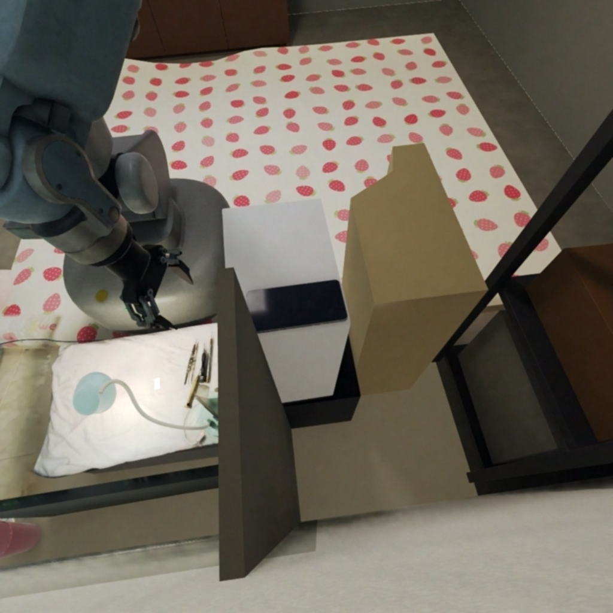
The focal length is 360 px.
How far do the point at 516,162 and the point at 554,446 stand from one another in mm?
1548

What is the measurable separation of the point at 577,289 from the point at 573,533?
0.59 meters

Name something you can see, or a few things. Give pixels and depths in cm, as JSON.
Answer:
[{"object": "smartphone", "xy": [318, 301], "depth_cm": 57.4}, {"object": "mint green desk lamp", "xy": [102, 395], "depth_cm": 74.2}]

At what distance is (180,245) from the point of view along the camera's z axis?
3.744ft

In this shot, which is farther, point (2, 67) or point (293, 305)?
point (293, 305)

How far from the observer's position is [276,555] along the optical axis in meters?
0.36

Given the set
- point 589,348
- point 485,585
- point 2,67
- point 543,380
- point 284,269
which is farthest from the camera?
point 543,380

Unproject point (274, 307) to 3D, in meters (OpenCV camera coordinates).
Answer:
(-0.050, 0.001, 0.568)

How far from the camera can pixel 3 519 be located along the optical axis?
1.07 metres

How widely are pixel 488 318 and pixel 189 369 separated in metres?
1.11

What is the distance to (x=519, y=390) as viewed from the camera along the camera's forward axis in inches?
34.62

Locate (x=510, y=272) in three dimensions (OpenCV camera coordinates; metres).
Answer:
(0.461, -0.076, 0.813)

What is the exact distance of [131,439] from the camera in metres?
0.98

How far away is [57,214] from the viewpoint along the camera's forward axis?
346 millimetres

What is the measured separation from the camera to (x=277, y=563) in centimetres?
30.4

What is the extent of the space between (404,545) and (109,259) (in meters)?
0.41

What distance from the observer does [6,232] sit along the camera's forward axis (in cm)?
168.4

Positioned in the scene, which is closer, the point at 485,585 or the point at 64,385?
the point at 485,585
